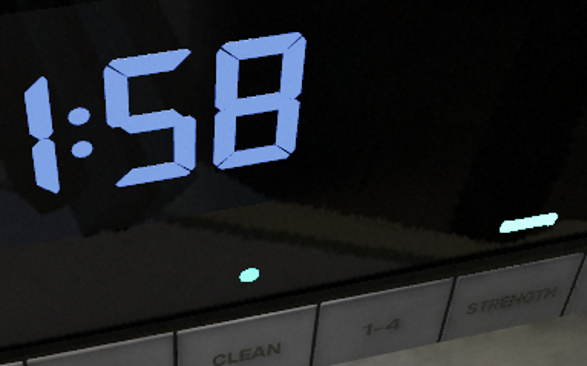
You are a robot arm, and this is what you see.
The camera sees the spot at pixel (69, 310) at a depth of 11 centimeters.
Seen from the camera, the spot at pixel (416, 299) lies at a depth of 12 centimeters.
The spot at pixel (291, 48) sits 9 centimeters from the camera.
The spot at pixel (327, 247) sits 11 centimeters from the camera.
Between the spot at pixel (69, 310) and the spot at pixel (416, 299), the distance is 4 centimeters.
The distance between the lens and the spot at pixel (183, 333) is 11 centimeters.
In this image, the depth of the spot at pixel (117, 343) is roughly 11 centimeters.
